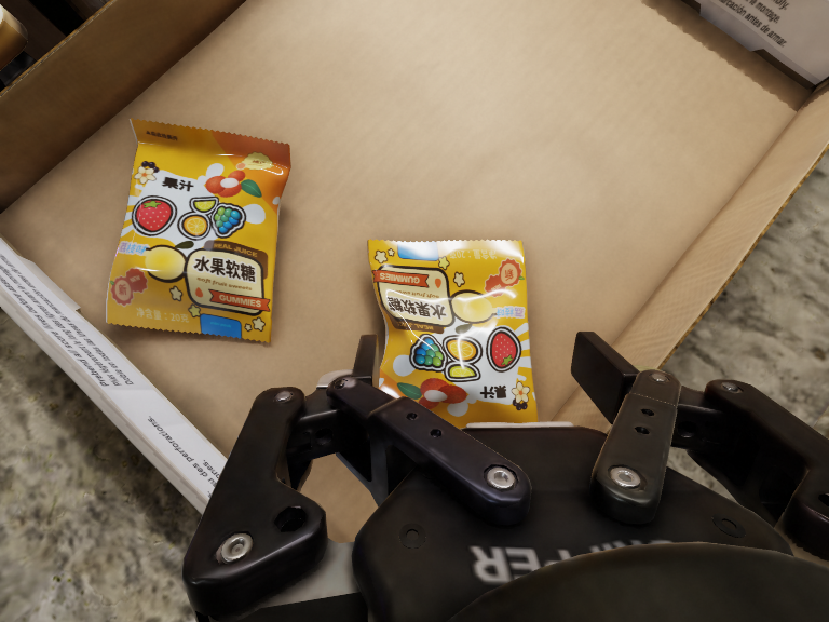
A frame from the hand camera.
**30 mm forward along the gripper axis — would that still leave it short of the surface at 804,136? True or false?**
true

**After going 40 mm forward, am I still short of the surface at 606,319? True or false?**
false

**You're looking through the wrist camera. How would you move to aim straight at the surface at 804,136? Answer in millimeters.**
right 188, up 93

**How big is the sideways gap from the hand to the surface at 376,46, and which way? Answer in millimeters.**
left 48

**The surface at 606,319 sits on which side of the fingers, left or right?**
right

**Along the direction of approach, how far does the surface at 376,46 lie ahead of the tips? Answer in millimeters. Number only.**
121

